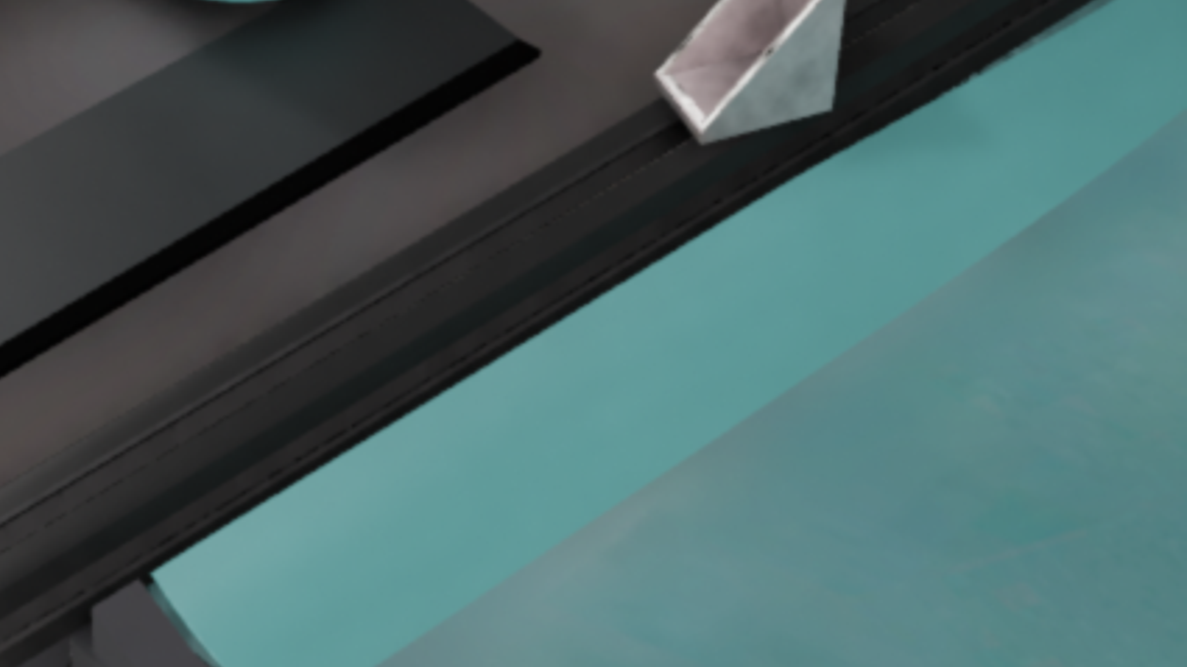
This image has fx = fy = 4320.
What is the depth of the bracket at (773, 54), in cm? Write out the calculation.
Real size ≈ 2.8 cm
Endpoints: (717, 5), (832, 106)
Apparent size = √((832 − 717)² + (106 − 5)²) = 153 px
Depth = focal length × real size / apparent size = 4320 × 2.8 / 153 = 79.1 cm
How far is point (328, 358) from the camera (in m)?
0.730
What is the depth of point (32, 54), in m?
0.829
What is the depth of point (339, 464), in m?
0.723
